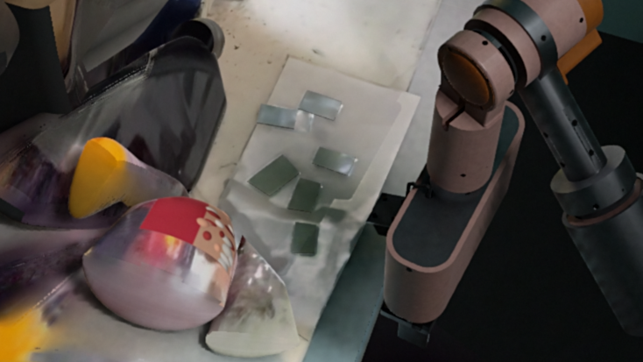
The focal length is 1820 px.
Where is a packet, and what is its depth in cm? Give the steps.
Position in the image: (185, 276)
Endpoints: (97, 240), (231, 281)
Size in the image = √((231 − 97)² + (281 − 240)²) = 140 px
Physical size ≈ 11.0 cm
Depth = focal length × physical size / size in the image = 1820 × 11.0 / 140 = 143.0 cm
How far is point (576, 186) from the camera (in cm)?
114.3
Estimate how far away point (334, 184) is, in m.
1.520
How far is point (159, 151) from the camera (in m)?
1.507
